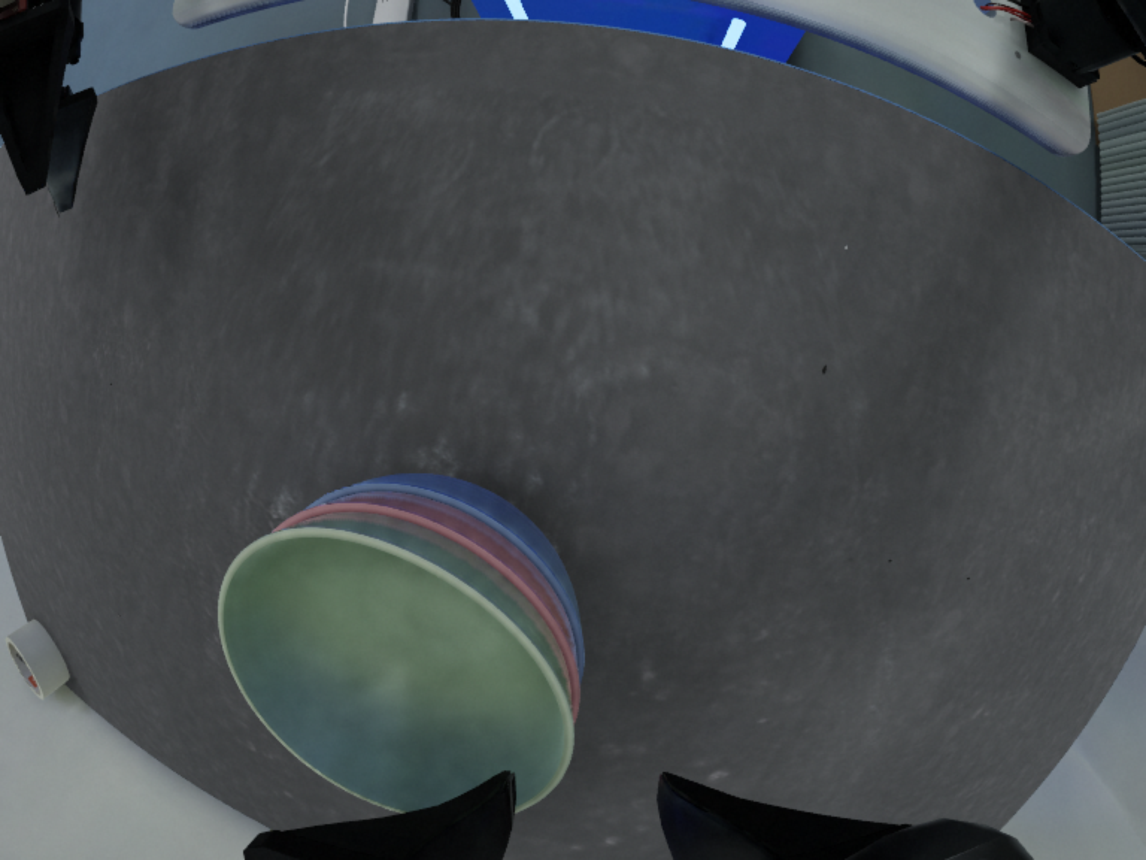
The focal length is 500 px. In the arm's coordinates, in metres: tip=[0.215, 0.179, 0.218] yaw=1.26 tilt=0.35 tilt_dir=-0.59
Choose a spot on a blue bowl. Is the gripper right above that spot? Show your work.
Blue bowl: pixel (525, 533)
Spot straight below the gripper: (606, 562)
Gap right in the picture ≈ -0.030 m
Gap up in the picture ≈ 0.044 m
Picture right, in the arm's axes = (cos(yaw), sin(yaw)) = (cos(1.26), sin(1.26)) = (0.306, 0.952)
Picture up, in the arm's axes = (-sin(yaw), cos(yaw)) = (-0.952, 0.306)
Move = gap right × picture right + gap up × picture up = -0.030 × (0.306, 0.952) + 0.044 × (-0.952, 0.306) = (-0.051, -0.015) m
New position = tip + move = (0.215, 0.179) + (-0.051, -0.015) = (0.164, 0.164) m
Distance to move = √((-0.051)² + (-0.015)²) = 0.053 m
Lined up (within 0.02 m)? 0.053 ≥ 0.02, so no
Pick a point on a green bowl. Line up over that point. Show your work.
Green bowl: pixel (402, 605)
Spot straight below the gripper: (606, 562)
Gap right in the picture ≈ -0.096 m
Gap up in the picture ≈ -0.008 m
Picture right, in the arm's axes = (cos(yaw), sin(yaw)) = (cos(1.26), sin(1.26)) = (0.306, 0.952)
Picture up, in the arm's axes = (-sin(yaw), cos(yaw)) = (-0.952, 0.306)
Move = gap right × picture right + gap up × picture up = -0.096 × (0.306, 0.952) + (-0.008) × (-0.952, 0.306) = (-0.022, -0.094) m
New position = tip + move = (0.215, 0.179) + (-0.022, -0.094) = (0.193, 0.085) m
Distance to move = √((-0.022)² + (-0.094)²) = 0.097 m
Lined up before moving (within 0.02 m)? 0.097 ≥ 0.02, so no
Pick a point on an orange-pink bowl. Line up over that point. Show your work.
Orange-pink bowl: pixel (511, 560)
Spot straight below the gripper: (606, 562)
Gap right in the picture ≈ -0.030 m
Gap up in the picture ≈ 0.045 m
Picture right, in the arm's axes = (cos(yaw), sin(yaw)) = (cos(1.26), sin(1.26)) = (0.306, 0.952)
Picture up, in the arm's axes = (-sin(yaw), cos(yaw)) = (-0.952, 0.306)
Move = gap right × picture right + gap up × picture up = -0.030 × (0.306, 0.952) + 0.045 × (-0.952, 0.306) = (-0.052, -0.015) m
New position = tip + move = (0.215, 0.179) + (-0.052, -0.015) = (0.163, 0.164) m
Distance to move = √((-0.052)² + (-0.015)²) = 0.054 m
Lined up before moving (within 0.02 m)? 0.054 ≥ 0.02, so no
